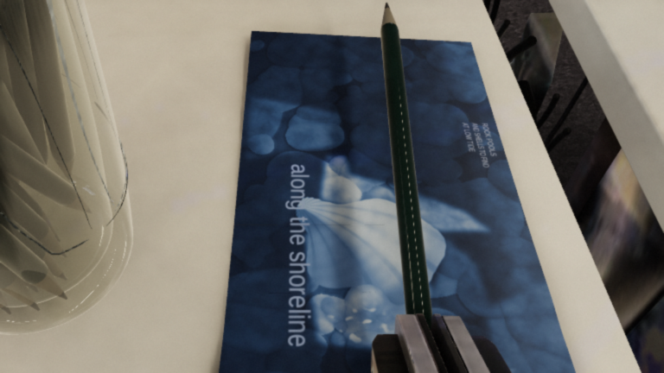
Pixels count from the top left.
how far is it the surface at (x=176, y=91) to the pencil at (x=410, y=230)
Measure in centimetres. Leave out the unit.
13.1
Which is nearer in depth, the pencil at (x=410, y=230) or the surface at (x=176, y=91)?
pencil at (x=410, y=230)
Guess how far the surface at (x=260, y=45) is from the lens. Measure in centimetres. Leave out the unit.
28.3
What is the distance between the camera and the surface at (x=562, y=142), in centimetres? Leave out the unit.
128.4
Quick one: depth of the surface at (x=529, y=3), in centimetres? Leave out the unit.
158.2
Which is the more distant of the surface at (x=242, y=64) and the surface at (x=110, y=337)?
surface at (x=242, y=64)
Less than 10 cm from the camera: is that where the surface at (x=507, y=265) is?
No.
